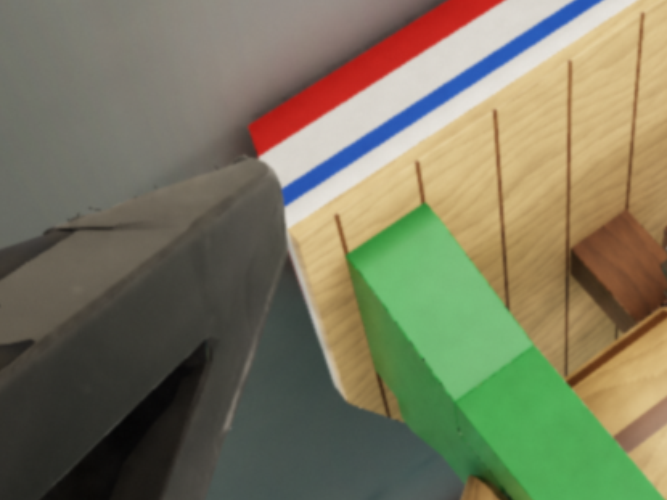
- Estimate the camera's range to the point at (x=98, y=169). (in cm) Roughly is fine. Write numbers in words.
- thirty-four centimetres
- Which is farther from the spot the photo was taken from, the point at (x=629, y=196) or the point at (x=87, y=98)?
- the point at (x=629, y=196)
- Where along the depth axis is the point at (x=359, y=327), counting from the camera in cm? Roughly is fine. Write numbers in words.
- thirty-eight centimetres
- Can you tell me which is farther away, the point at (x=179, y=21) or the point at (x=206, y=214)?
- the point at (x=179, y=21)
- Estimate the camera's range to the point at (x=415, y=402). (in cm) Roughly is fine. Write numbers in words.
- thirty-eight centimetres
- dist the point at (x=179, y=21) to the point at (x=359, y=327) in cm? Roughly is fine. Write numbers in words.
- ten centimetres
